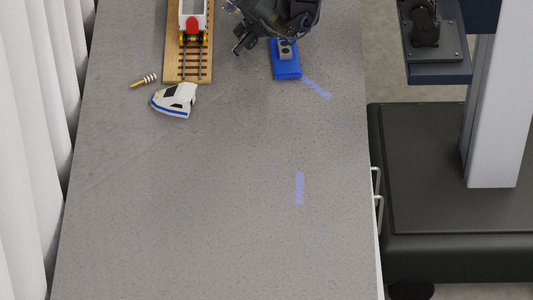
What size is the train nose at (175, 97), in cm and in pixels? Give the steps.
Actual size ≈ 8.9 cm
Edge pixels: (154, 93), (194, 101)
Apparent size = √((194 - 154)² + (101 - 93)²) = 41 px
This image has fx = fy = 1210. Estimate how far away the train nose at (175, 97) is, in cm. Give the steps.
Distance from the camera = focal length × actual size / apparent size = 1210 × 8.9 / 41 = 262.7 cm
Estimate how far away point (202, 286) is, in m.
2.29
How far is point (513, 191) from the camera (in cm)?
316.3
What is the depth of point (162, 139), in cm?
255.1
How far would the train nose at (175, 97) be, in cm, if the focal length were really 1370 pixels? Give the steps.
Distance from the camera = focal length × actual size / apparent size = 1370 × 8.9 / 41 = 297.4 cm
